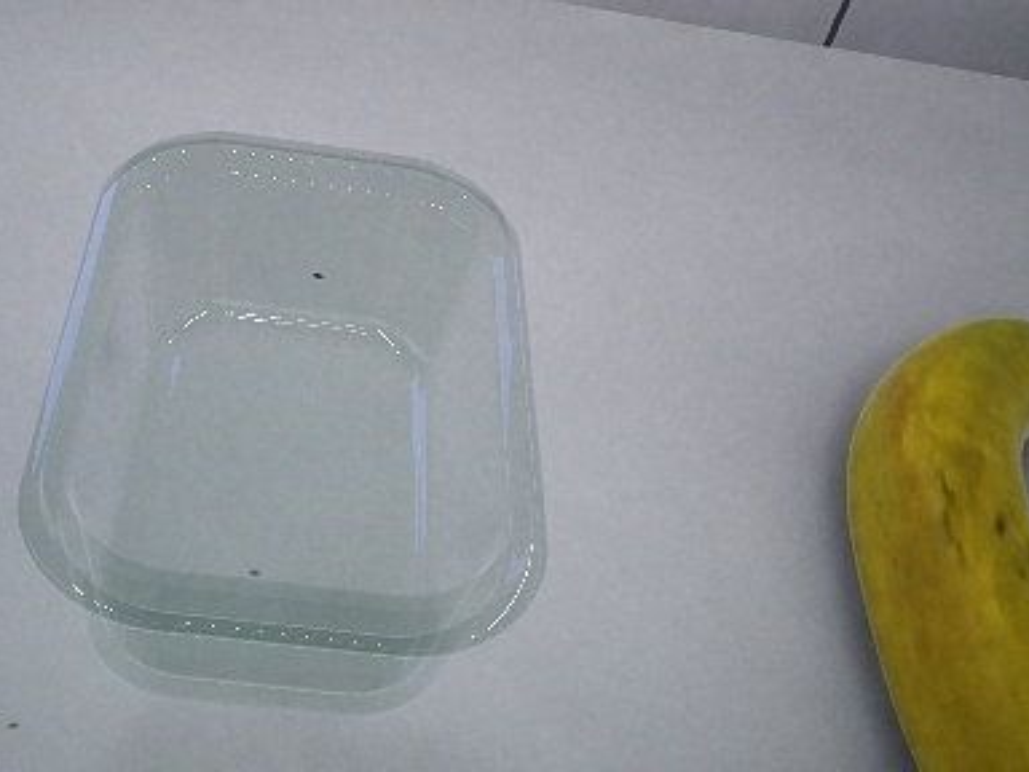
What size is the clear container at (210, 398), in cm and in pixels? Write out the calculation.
Actual size ≈ 9.7 cm
Opposite edges: (43, 393), (540, 462)
Apparent size = √((540 - 43)² + (462 - 393)²) = 502 px
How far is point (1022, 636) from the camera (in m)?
0.264
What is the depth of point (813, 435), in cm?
35.3
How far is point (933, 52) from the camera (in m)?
0.518
